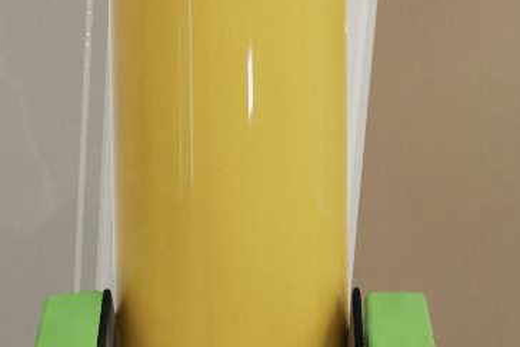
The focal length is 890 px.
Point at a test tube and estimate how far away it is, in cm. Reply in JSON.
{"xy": [263, 89], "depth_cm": 9.0}
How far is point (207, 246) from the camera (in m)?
0.092
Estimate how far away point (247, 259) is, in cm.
9.2
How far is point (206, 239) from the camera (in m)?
0.091
